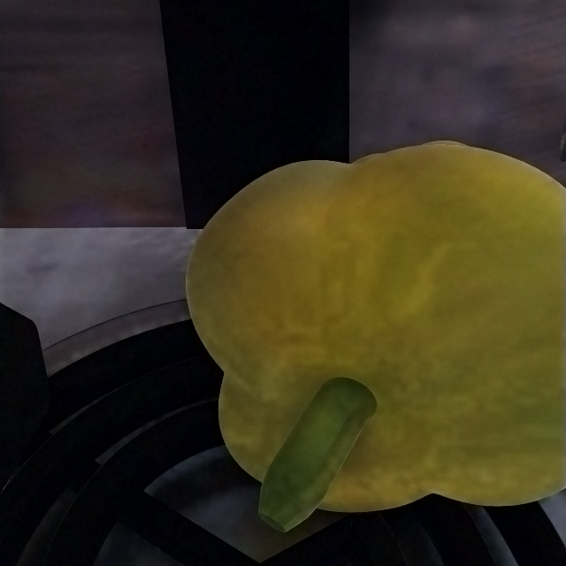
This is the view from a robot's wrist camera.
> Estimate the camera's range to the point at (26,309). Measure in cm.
14.5
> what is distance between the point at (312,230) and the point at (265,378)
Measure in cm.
1.7
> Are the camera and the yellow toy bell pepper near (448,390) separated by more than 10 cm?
no
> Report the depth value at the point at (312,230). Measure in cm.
6.2
